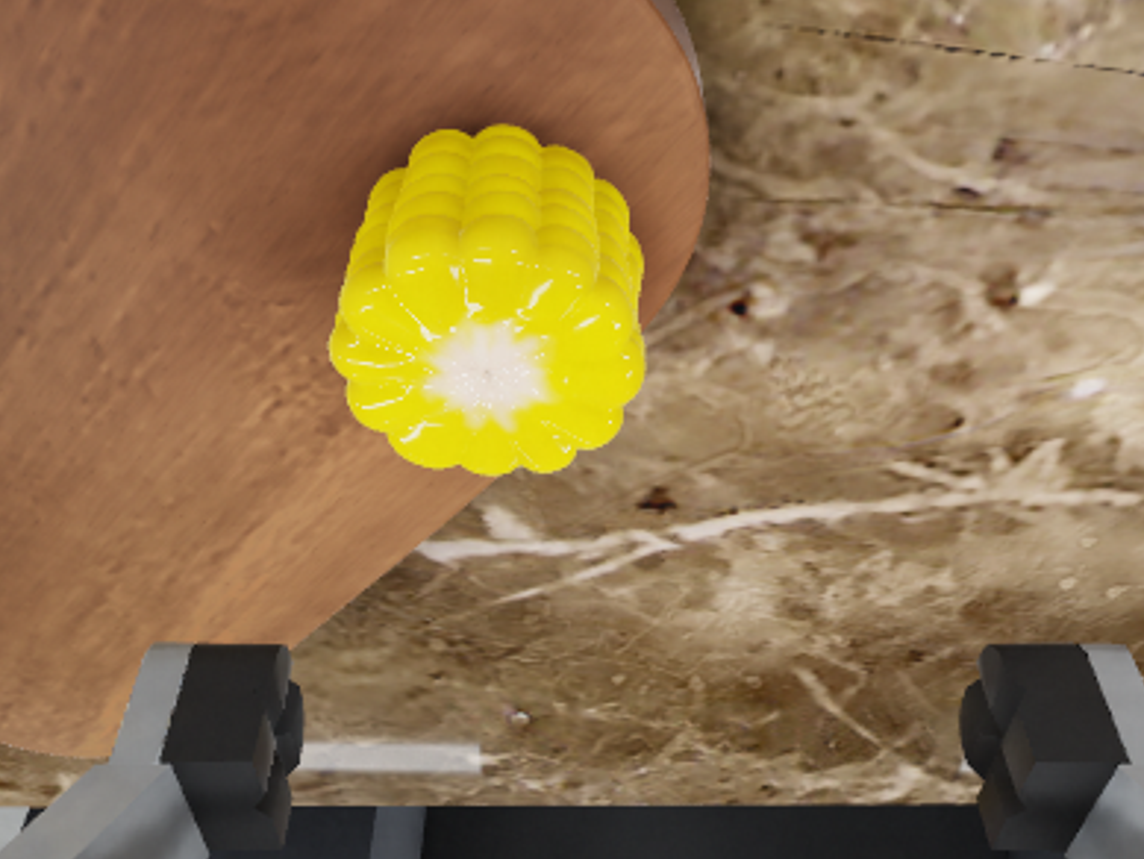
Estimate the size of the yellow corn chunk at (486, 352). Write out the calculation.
Actual size ≈ 5.1 cm
Edges: (486, 130), (486, 473)
Size in the image = 473 − 130 = 343 px
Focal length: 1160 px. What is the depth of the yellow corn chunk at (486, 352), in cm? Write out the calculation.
Depth = focal length × actual size / size in the image = 1160 × 5.1 / 343 = 17.2 cm
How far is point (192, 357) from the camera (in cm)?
20.6
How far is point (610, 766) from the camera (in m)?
0.331
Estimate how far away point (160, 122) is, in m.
0.175
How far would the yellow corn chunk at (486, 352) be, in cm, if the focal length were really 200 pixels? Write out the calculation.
Depth = focal length × actual size / size in the image = 200 × 5.1 / 343 = 3.0 cm
